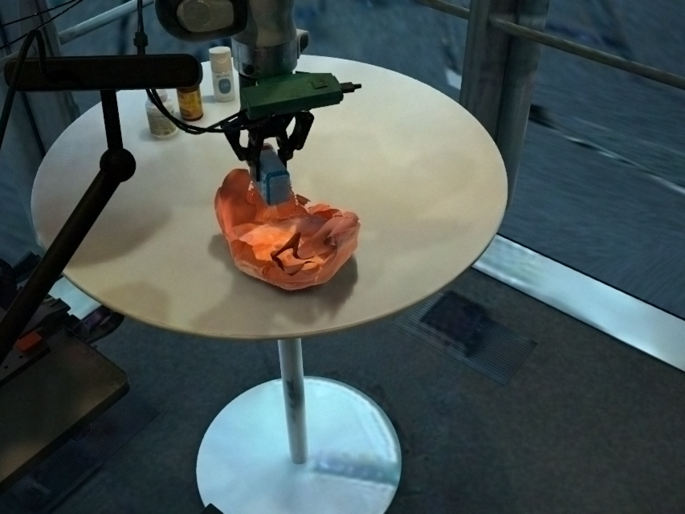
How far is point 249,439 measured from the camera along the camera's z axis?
7.424 feet

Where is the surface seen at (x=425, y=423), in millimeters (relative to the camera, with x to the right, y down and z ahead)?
(252, 507, 2312)

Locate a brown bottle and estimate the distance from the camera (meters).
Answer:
[194,103], 1.581 meters

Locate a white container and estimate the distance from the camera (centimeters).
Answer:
[223,80], 163.2 centimeters

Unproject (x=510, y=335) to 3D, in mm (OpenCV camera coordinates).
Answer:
(567, 264, 2563)

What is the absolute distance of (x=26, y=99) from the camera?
2.33 m

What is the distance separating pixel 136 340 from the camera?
2564 millimetres

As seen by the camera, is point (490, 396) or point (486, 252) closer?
point (490, 396)

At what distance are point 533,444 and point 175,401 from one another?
3.613ft

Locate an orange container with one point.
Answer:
[305, 256]

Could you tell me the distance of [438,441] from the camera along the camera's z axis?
2266mm

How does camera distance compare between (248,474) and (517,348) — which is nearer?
(248,474)

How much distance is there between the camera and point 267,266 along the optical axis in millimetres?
1178

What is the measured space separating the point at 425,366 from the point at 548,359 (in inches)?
16.12

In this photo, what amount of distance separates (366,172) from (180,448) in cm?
119.0

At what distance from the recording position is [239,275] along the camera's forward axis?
1.26m

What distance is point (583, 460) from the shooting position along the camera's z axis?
7.261 feet

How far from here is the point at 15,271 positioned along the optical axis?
1414 millimetres

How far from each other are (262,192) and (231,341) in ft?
4.85

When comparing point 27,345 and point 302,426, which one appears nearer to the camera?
point 27,345
